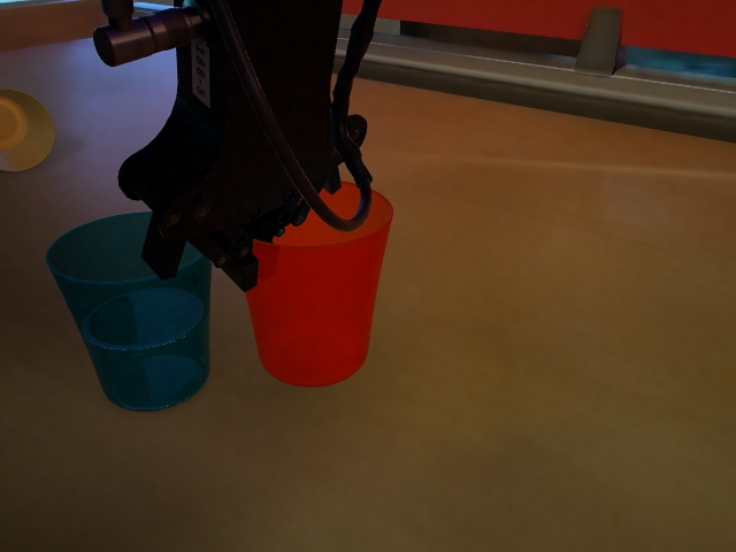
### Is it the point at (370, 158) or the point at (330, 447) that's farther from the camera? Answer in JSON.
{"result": "point at (370, 158)"}

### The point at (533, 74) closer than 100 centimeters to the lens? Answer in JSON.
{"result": true}

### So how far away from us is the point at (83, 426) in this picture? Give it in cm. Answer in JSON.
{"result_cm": 32}

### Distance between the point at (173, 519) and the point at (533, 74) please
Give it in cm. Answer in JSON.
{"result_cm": 73}

